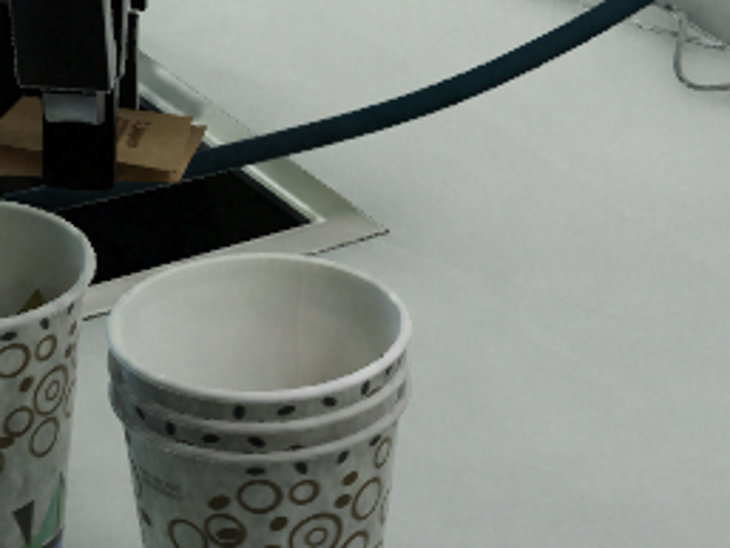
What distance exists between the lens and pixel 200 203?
1776mm

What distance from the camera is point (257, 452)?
132.3 centimetres

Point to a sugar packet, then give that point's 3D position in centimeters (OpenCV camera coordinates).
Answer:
(151, 149), at (-6.3, -3.7, 137.3)

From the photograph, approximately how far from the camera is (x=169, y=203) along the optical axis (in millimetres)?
1799

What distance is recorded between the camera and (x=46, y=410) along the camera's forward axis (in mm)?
1423

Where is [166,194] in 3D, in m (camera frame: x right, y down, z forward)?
(-0.077, -0.031, 1.799)

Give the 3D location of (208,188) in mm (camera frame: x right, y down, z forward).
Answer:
(-60, -32, 1766)

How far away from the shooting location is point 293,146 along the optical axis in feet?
4.82

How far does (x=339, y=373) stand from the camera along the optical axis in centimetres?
139.3

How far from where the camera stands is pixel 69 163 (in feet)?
4.47

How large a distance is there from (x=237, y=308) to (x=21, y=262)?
101 mm

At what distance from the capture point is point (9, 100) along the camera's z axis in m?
1.90

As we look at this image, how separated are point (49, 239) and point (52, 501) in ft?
0.27
